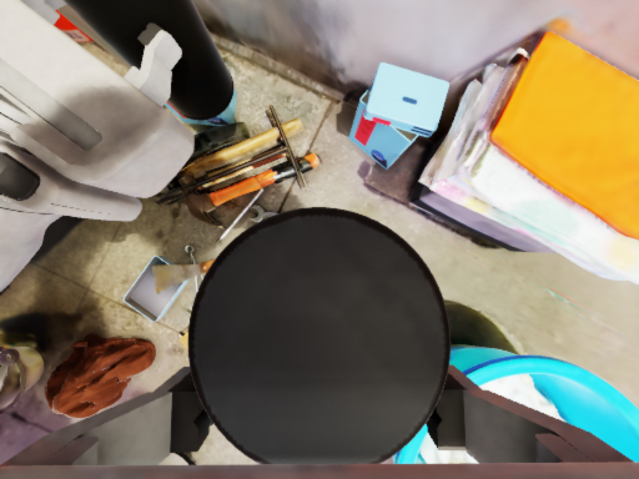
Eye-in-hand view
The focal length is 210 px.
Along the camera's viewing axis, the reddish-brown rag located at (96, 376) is 41.4cm out.
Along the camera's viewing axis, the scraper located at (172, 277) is 42.9cm out.
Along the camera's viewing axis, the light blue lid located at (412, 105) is 32.1cm out.
